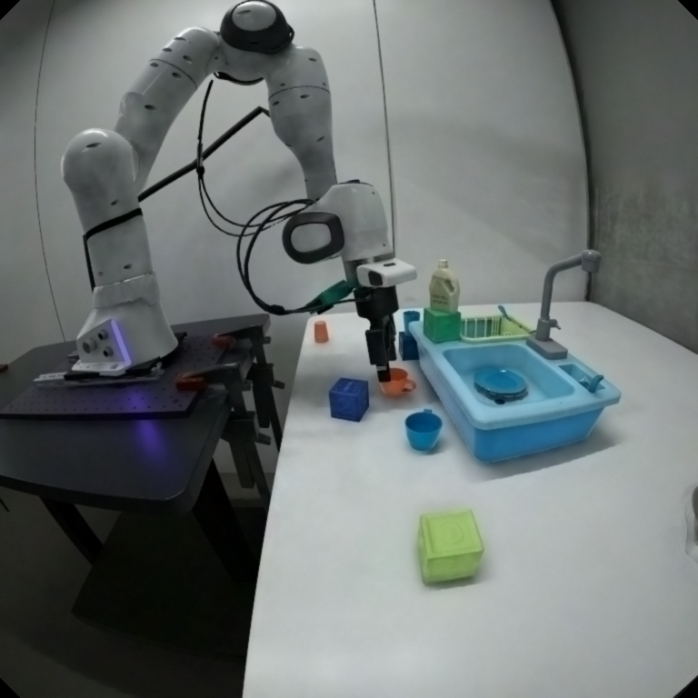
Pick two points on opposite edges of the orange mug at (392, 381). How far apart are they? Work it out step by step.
Real size: about 5.2 cm
Opposite edges: (380, 385), (407, 378)
Size in pixels = sqrt((407 - 380)^2 + (385 - 378)^2) = 28 px
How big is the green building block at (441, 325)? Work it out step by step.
Real size: about 5.6 cm
Opposite edges: (440, 342), (442, 311)
Size in pixels = sqrt((442 - 440)^2 + (342 - 311)^2) = 31 px
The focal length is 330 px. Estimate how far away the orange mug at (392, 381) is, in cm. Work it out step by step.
Distance = focal length * real size / size in pixels = 330 * 5.2 / 28 = 61.3 cm
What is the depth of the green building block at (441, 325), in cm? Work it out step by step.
Distance = focal length * real size / size in pixels = 330 * 5.6 / 31 = 59.6 cm
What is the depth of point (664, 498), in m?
0.274
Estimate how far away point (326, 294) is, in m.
0.520
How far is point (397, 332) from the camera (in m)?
0.949
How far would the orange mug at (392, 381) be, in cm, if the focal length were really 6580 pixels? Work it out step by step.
Distance = focal length * real size / size in pixels = 6580 * 5.2 / 28 = 1222.0 cm
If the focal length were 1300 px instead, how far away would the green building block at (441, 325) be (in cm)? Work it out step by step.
Distance = focal length * real size / size in pixels = 1300 * 5.6 / 31 = 234.8 cm
